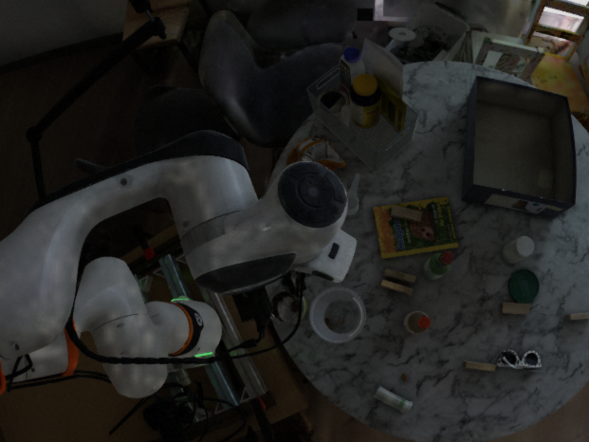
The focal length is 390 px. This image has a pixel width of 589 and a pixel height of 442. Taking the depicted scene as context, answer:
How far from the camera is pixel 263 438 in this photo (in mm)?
1519

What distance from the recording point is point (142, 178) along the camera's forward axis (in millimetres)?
374

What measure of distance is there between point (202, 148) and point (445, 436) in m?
0.828

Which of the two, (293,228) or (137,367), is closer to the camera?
(293,228)

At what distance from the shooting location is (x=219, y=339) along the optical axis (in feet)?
2.967

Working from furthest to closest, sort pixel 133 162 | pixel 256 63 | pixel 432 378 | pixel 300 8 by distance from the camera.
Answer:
pixel 300 8
pixel 256 63
pixel 432 378
pixel 133 162

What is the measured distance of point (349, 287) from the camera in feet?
2.953

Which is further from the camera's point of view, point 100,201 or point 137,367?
point 137,367

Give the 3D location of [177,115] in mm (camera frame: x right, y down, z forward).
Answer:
(-471, -423, 1463)

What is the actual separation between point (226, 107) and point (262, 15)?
0.642 metres

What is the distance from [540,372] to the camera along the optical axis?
0.755 metres

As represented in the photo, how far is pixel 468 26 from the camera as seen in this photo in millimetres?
1647

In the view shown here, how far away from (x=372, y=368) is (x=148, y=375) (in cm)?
51.6

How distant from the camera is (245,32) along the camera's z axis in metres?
1.340

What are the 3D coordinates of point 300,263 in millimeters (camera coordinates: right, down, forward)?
(7, 51, 467)

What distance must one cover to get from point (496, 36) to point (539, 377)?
1.528 meters

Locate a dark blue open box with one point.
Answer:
(541,139)

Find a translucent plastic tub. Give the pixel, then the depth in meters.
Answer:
(335, 305), 0.894 meters

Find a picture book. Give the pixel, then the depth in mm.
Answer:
[399, 240], 898 mm

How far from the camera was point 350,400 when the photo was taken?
83.0 cm
